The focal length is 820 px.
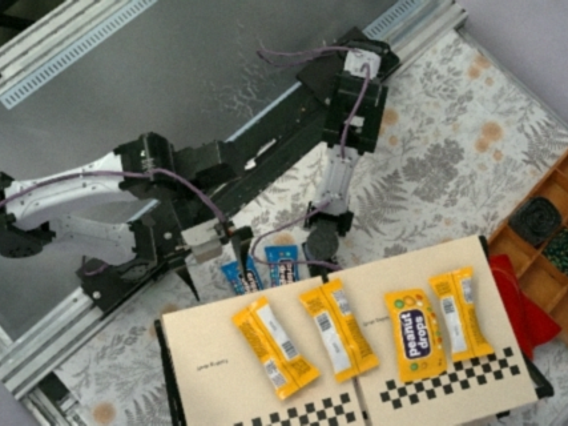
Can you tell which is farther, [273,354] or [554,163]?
[554,163]

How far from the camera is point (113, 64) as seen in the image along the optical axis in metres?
1.741

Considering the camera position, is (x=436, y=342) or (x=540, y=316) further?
(x=540, y=316)

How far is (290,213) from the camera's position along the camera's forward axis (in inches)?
65.37

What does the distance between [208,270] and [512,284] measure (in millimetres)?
580

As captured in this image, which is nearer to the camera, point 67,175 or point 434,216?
point 67,175

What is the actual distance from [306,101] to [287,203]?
0.230m

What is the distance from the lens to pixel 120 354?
1548 mm

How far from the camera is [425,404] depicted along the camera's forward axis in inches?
43.71

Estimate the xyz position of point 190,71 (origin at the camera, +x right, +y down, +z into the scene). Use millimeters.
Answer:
(-198, -301, 1747)

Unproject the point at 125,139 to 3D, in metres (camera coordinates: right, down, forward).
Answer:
(-0.325, -0.151, 1.687)

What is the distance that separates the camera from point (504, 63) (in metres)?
1.856

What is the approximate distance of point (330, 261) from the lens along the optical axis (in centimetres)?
146.2

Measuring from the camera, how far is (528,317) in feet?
5.044

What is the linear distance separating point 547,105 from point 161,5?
0.881m

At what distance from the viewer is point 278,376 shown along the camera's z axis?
3.595 ft

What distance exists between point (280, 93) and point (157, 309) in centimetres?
52.2
